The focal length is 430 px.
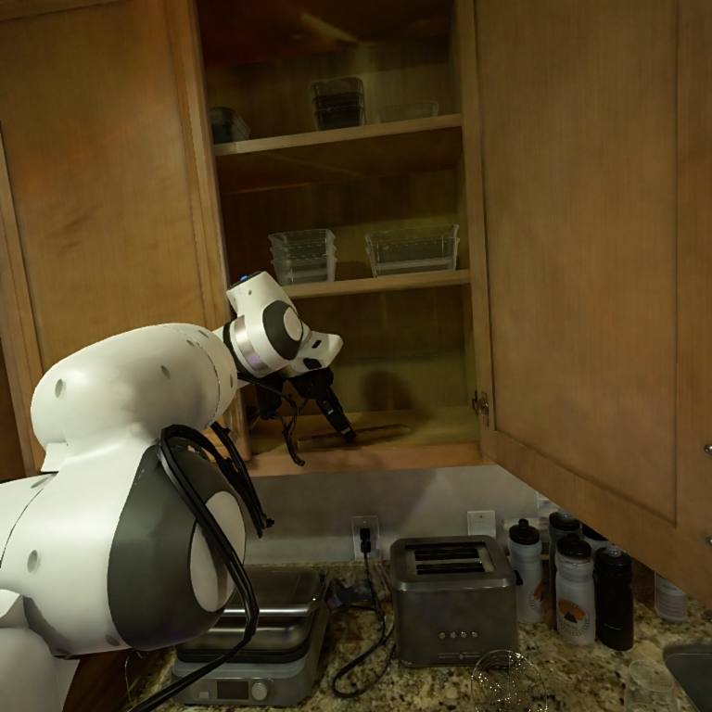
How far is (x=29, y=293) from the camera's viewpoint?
0.789 metres

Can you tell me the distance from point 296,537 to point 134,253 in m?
0.800

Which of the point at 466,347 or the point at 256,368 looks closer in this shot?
the point at 256,368

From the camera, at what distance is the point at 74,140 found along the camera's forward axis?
2.454 ft

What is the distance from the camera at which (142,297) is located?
77.4 cm

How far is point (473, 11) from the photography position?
2.052ft

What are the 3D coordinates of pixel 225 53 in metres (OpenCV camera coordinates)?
(-0.288, -0.670, 0.949)

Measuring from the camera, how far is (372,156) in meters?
0.854

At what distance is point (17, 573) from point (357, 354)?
855 millimetres

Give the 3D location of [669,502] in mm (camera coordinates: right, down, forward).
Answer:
(289, 135, 394)

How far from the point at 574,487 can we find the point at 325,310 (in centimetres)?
68.5

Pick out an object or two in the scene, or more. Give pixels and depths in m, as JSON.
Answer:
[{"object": "silver toaster", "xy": [440, 612], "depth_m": 0.876}, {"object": "white squeeze bottle", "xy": [569, 584], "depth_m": 0.917}]

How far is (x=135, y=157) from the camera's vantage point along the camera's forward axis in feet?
2.435

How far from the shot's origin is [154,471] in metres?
0.260

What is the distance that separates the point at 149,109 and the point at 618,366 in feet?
2.652

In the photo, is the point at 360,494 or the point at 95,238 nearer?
the point at 95,238

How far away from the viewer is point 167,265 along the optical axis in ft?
2.501
